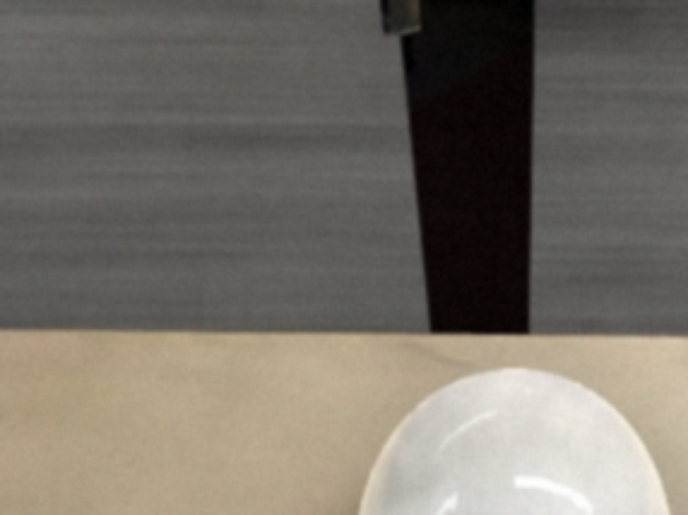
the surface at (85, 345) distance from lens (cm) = 20.8
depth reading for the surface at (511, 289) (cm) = 89.5
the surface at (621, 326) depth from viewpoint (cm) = 123.4
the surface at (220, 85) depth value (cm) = 148.5
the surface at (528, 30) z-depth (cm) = 64.3
